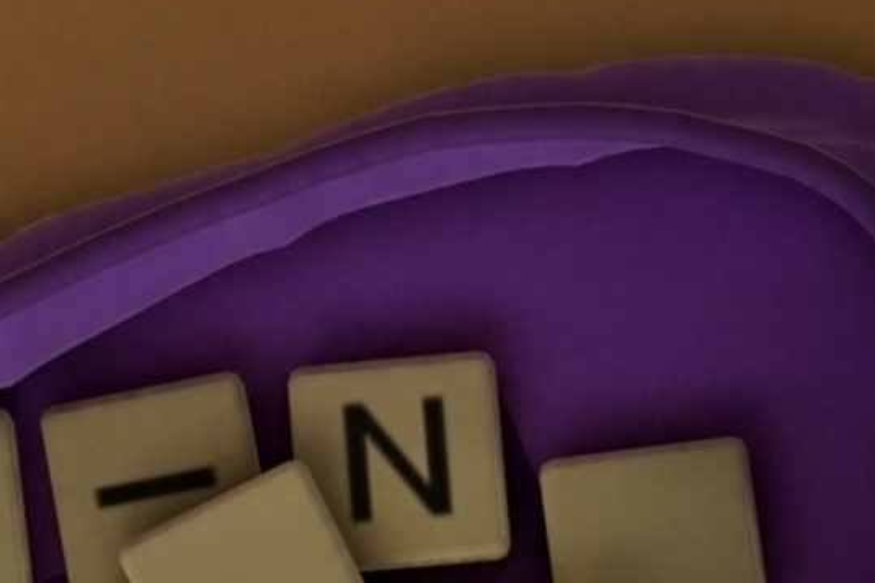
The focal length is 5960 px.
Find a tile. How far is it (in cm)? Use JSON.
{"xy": [350, 423], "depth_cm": 53.9}
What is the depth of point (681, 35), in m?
0.573
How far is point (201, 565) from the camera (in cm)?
53.3
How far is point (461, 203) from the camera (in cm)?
54.8
